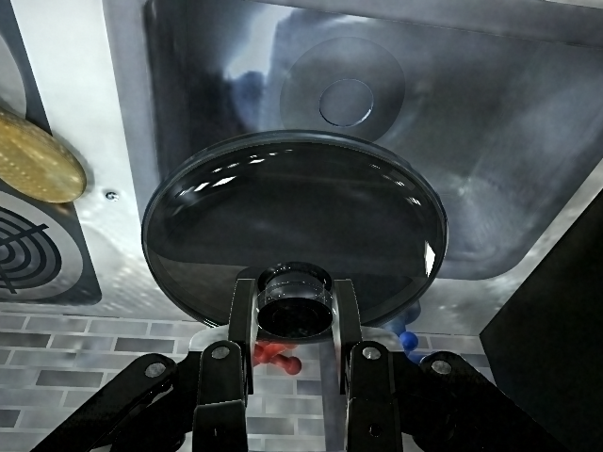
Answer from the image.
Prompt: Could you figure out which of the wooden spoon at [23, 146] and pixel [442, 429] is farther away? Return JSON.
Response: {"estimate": "wooden spoon at [23, 146]"}

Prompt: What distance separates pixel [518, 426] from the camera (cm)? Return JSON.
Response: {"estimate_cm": 10.3}

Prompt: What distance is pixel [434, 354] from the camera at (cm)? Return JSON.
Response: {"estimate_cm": 12.5}

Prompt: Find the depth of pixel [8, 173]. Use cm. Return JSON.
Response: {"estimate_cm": 22.8}

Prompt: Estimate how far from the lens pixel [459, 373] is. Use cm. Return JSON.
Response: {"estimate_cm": 11.8}

